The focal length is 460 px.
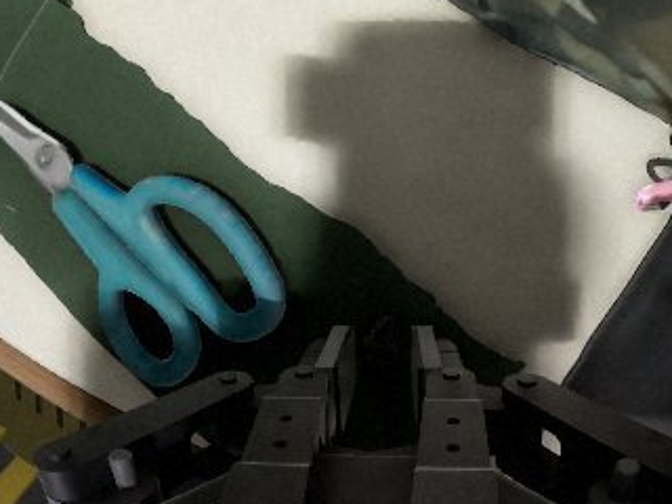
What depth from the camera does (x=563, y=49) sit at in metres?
0.14

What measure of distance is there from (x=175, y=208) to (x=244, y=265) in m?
0.04

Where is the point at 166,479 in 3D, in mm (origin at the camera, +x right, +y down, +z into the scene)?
(-38, 50, 89)

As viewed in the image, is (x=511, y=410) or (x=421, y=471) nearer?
(x=421, y=471)

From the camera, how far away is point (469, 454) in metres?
0.07

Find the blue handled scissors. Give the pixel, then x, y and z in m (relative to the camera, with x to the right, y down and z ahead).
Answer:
(129, 227), at (-0.078, -0.008, 0.163)

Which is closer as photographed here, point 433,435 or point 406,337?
point 433,435

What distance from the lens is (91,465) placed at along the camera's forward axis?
0.244ft

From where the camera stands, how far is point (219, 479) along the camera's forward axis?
0.246 feet

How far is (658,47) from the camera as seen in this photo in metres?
0.12

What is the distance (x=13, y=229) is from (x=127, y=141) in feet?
0.27

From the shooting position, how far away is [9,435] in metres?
0.61

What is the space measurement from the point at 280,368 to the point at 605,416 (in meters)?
0.12

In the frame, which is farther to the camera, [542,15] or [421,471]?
[542,15]

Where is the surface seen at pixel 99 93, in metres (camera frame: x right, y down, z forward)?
(-0.099, -0.062, 0.166)

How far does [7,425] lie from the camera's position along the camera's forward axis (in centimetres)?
61.2

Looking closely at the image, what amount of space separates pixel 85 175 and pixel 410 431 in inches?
6.44

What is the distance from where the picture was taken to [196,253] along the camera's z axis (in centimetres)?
17.3
